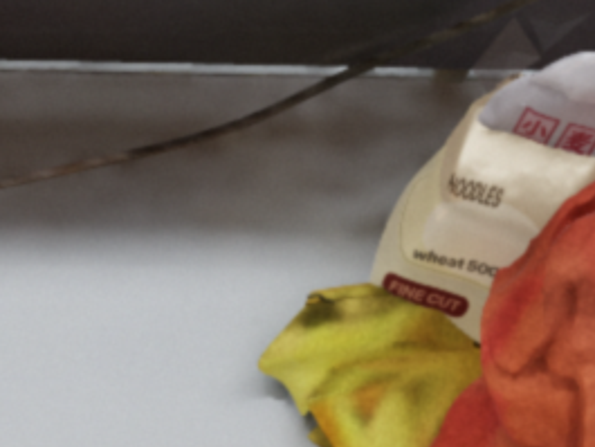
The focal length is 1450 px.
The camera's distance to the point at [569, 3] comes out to 807 mm.
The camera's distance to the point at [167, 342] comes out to 780 mm.
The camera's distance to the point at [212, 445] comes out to 757 mm.
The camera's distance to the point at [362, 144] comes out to 853 mm.
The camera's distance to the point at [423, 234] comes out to 728 mm.
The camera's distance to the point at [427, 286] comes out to 749 mm.
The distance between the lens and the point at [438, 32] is 791 mm.
